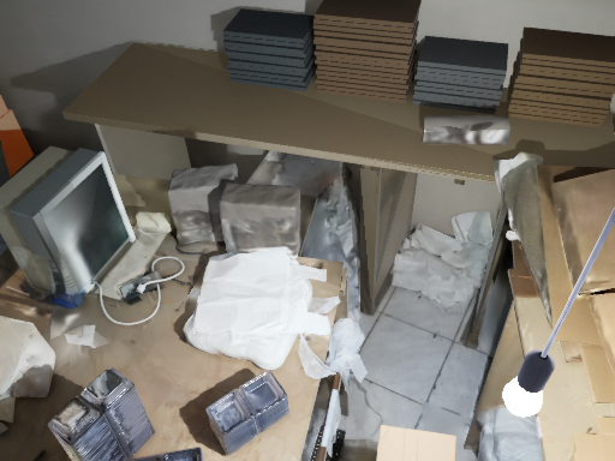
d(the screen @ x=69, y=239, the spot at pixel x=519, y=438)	191 cm
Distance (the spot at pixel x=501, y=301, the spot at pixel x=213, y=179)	158 cm
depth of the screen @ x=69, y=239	188 cm
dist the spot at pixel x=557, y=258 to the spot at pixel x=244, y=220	107 cm
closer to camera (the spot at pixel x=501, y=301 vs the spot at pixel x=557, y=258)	the spot at pixel x=557, y=258
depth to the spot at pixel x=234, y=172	203 cm
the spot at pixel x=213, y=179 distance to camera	200 cm
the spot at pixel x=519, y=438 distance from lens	228 cm
